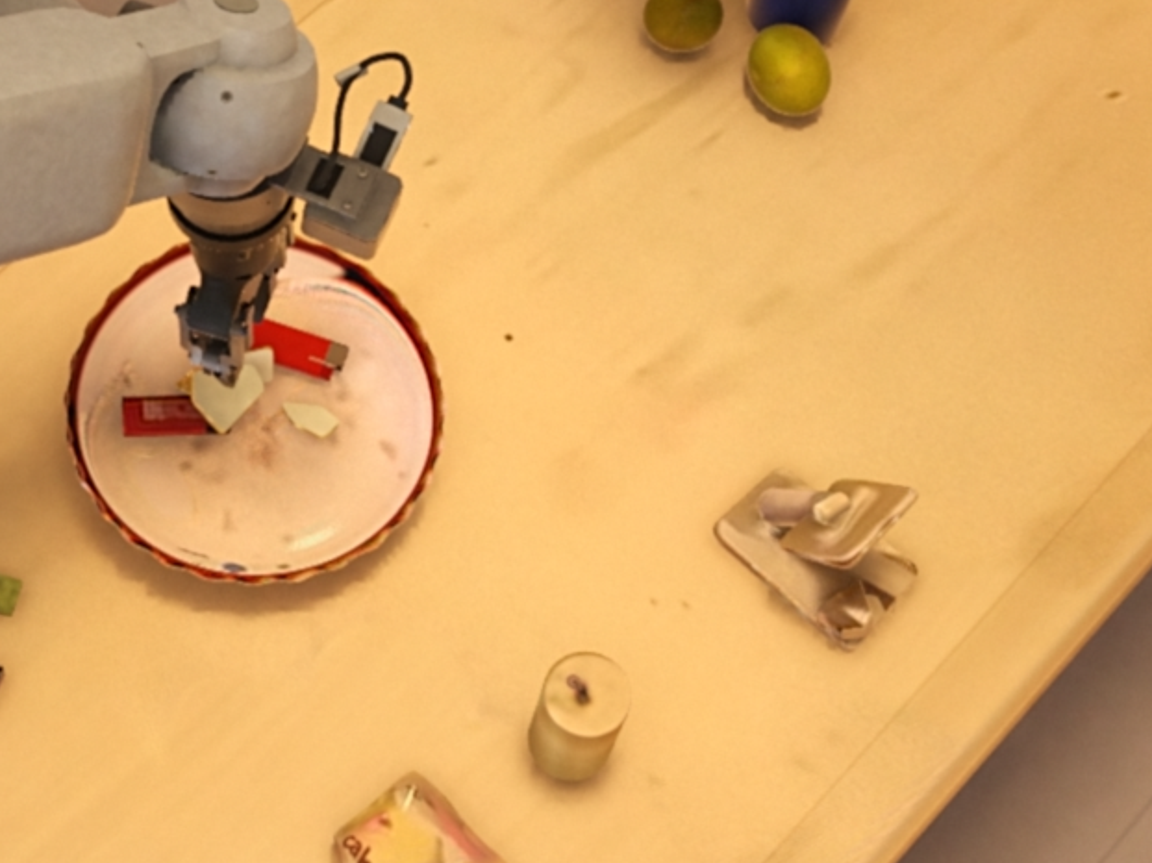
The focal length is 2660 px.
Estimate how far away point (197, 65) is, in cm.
125.4
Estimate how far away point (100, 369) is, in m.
1.610
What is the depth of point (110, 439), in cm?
159.8
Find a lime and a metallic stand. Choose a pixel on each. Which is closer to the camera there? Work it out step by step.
Lime: at (771, 63), depth ≈ 173.0 cm
Metallic stand: at (841, 556), depth ≈ 152.7 cm
Depths: 152.7 < 173.0
Answer: metallic stand
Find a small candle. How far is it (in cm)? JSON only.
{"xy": [591, 713], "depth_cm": 148.0}
